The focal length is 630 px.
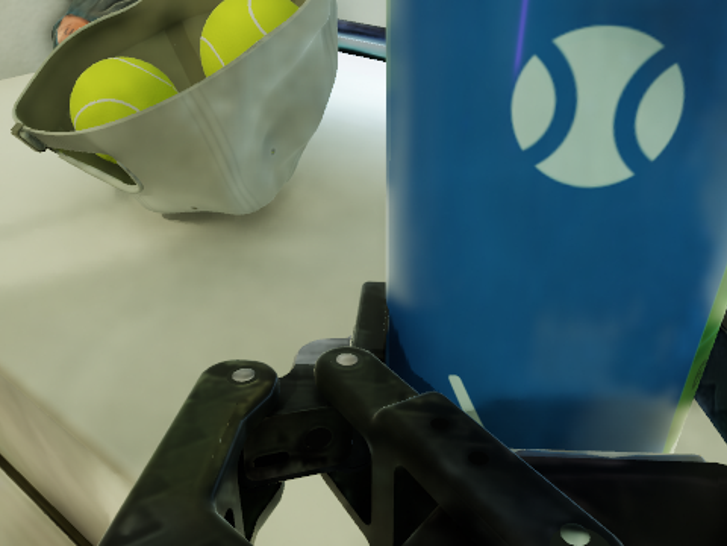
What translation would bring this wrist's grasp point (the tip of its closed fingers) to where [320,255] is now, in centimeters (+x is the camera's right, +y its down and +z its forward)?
(-6.8, -1.9, 18.1)

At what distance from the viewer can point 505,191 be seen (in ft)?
0.32

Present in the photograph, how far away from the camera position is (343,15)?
0.63 metres

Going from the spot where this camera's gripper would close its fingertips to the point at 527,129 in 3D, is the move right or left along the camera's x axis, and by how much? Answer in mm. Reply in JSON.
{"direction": "left", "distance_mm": 20}

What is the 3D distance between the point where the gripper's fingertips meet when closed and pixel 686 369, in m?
0.05

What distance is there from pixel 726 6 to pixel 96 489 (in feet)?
1.15

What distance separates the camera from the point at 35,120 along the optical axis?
0.39 m

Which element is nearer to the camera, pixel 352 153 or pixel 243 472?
pixel 243 472

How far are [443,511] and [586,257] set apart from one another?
0.149ft

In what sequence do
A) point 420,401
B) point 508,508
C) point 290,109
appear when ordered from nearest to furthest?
point 508,508
point 420,401
point 290,109

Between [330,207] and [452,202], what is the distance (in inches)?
11.69

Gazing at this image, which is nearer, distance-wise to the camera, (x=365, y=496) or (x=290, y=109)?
(x=365, y=496)

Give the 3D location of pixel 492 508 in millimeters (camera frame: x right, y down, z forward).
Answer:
(16, 29, 77)

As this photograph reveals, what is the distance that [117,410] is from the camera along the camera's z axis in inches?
10.05

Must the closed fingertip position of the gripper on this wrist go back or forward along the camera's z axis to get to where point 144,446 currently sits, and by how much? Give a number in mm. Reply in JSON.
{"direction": "forward", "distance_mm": 69}

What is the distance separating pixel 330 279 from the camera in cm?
33.1

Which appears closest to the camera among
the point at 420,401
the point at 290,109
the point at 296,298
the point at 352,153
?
the point at 420,401

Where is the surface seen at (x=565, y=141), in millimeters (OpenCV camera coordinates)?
(30, -19, 91)

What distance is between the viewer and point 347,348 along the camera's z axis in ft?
0.40

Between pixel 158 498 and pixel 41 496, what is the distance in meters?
0.40

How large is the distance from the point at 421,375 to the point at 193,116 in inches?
7.68

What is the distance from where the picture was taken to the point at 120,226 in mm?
382

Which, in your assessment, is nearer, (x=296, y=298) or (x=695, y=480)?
(x=695, y=480)

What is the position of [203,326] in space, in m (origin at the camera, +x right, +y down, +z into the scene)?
(-0.075, 0.025, 0.299)

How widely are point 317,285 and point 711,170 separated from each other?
24.7cm

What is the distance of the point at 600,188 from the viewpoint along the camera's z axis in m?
0.09

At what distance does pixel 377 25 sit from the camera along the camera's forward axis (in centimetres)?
60.5
